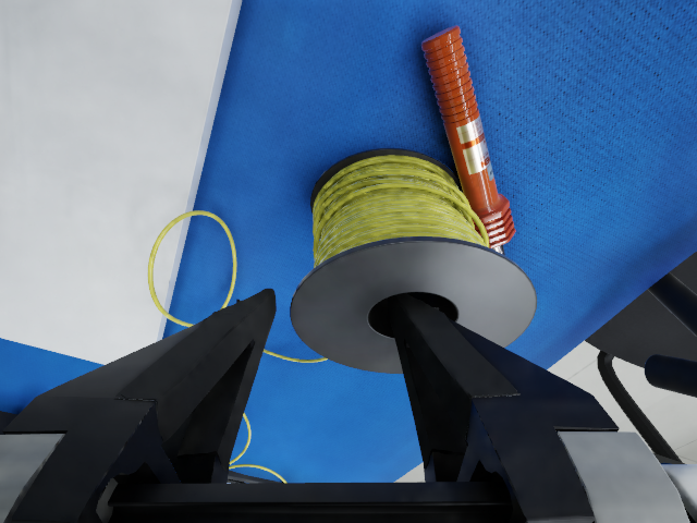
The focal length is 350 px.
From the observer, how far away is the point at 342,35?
160mm

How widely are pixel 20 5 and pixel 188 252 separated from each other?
0.14 meters

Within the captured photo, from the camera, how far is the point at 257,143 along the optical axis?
18.9 centimetres

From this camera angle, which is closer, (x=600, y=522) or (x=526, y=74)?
(x=600, y=522)

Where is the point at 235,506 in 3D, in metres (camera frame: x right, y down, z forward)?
(-0.020, 0.044, 0.062)

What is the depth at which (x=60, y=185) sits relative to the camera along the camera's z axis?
18.8cm

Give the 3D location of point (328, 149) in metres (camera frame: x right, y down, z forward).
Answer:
(-0.011, -0.061, 0.191)

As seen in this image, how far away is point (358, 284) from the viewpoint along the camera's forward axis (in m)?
0.12

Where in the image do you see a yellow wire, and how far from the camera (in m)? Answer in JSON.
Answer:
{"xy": [149, 279], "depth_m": 0.180}

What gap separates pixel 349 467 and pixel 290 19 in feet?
1.45

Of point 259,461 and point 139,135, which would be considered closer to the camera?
point 139,135

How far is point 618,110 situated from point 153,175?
0.24 meters

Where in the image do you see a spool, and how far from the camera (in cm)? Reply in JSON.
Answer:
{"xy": [368, 217], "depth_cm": 14.0}

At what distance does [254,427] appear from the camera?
1.198ft

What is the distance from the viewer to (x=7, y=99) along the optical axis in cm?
16.2

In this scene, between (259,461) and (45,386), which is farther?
(259,461)

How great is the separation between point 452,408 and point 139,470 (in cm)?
6.4

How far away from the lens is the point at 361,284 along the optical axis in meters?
0.12

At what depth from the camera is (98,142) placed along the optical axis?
6.83 inches
